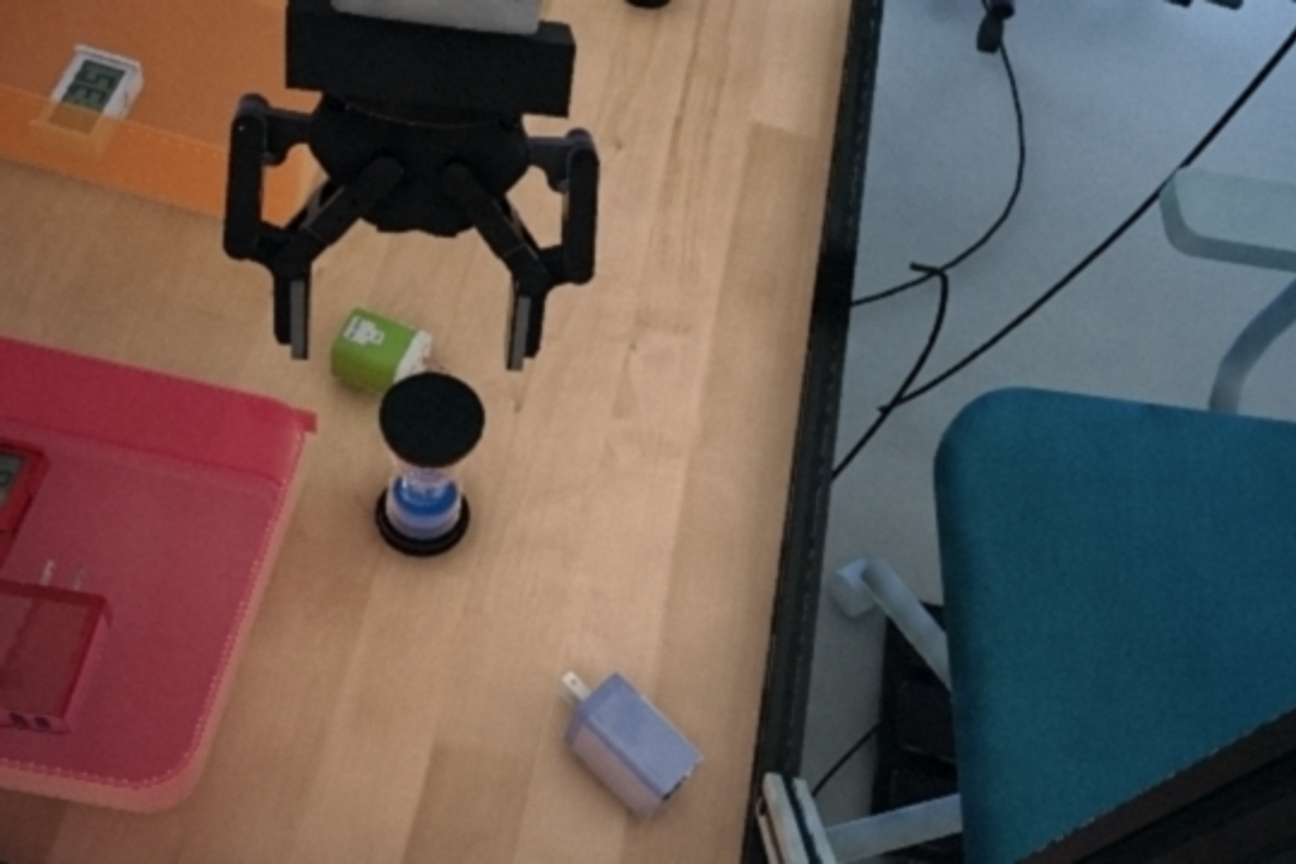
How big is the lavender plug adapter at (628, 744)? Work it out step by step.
True size ≈ 7.4 cm
Endpoints: (563, 679), (674, 790)
Size in pixels = √((674 − 563)² + (790 − 679)²) = 157 px
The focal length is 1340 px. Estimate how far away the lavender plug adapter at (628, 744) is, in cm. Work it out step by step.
Distance from the camera = focal length × true size ÷ size in pixels = 1340 × 7.4 ÷ 157 = 63.2 cm
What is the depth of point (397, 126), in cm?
50.7
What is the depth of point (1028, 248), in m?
1.927
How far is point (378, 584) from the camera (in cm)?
65.1
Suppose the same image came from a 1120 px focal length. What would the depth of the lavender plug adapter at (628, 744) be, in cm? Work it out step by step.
Distance from the camera = focal length × true size ÷ size in pixels = 1120 × 7.4 ÷ 157 = 52.8 cm
